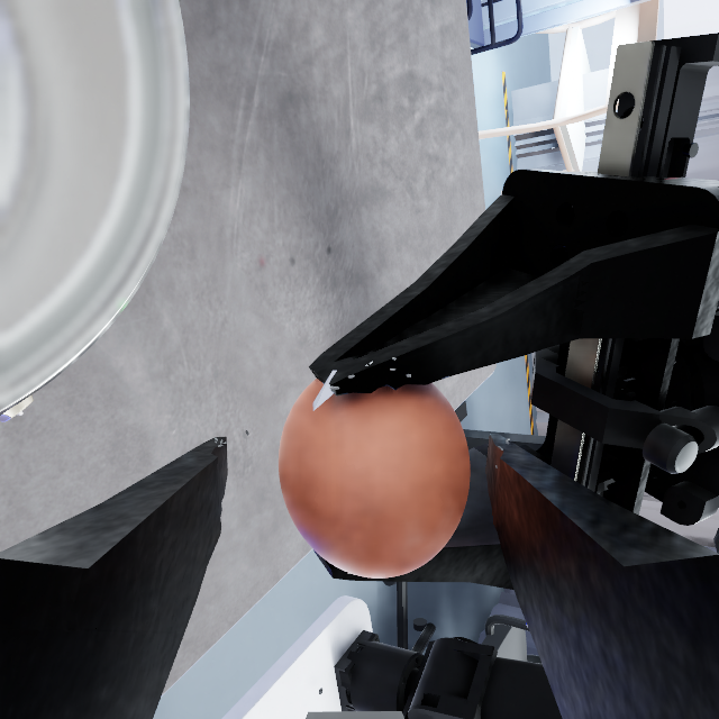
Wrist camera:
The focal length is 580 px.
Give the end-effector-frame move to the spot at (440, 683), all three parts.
right by 6.6 cm, down by 33.8 cm and forward by 21.6 cm
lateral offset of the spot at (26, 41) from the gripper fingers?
left by 12.6 cm
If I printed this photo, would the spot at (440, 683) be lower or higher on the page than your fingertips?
lower
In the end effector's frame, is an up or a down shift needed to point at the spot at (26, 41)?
up
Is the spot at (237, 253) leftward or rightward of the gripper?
left
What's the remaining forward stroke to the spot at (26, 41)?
13.5 cm
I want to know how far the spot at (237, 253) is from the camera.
41.5 cm
